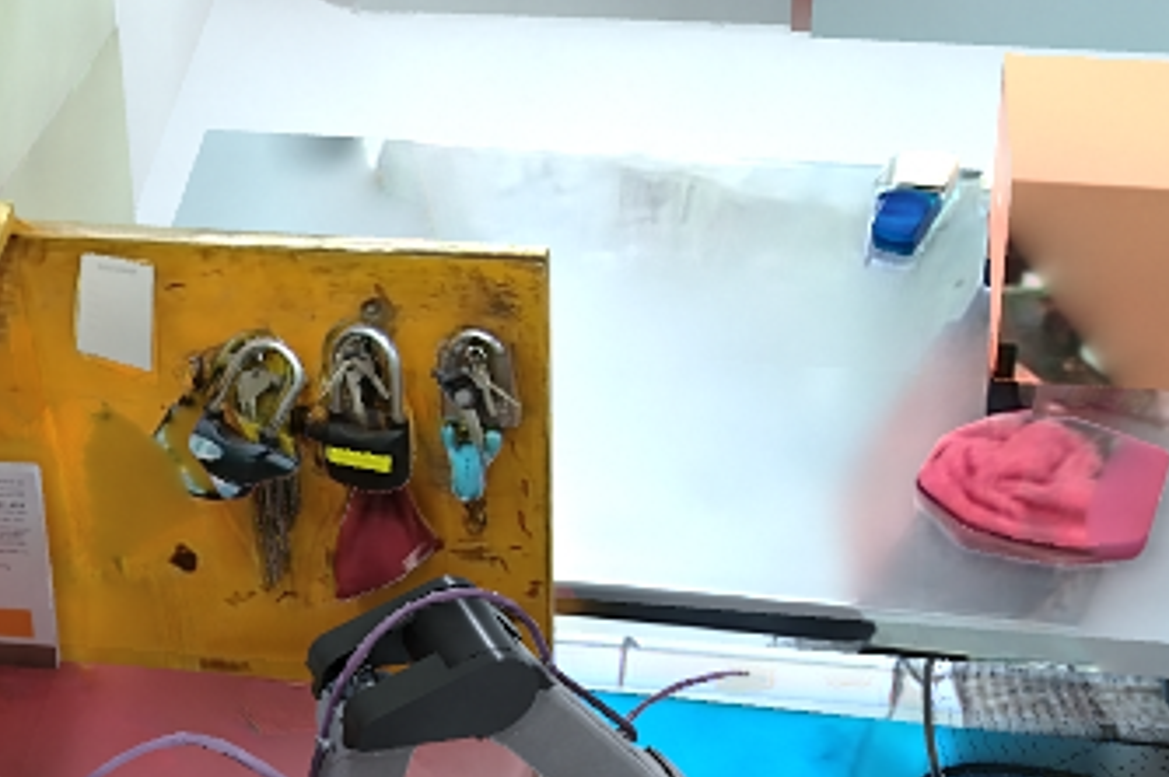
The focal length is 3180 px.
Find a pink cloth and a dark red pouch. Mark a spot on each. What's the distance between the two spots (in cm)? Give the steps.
Pink cloth: at (1002, 498), depth ≈ 259.6 cm
Dark red pouch: at (362, 544), depth ≈ 243.8 cm
Gap across the image ≈ 52.8 cm
Depth gap = 259.6 − 243.8 = 15.8 cm
Distance = √(gap across the image² + depth gap²) = √(52.8² + 15.8²) = 55.1 cm
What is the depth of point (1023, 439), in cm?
265.4
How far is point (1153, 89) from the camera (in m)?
2.73
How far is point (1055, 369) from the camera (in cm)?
266.8
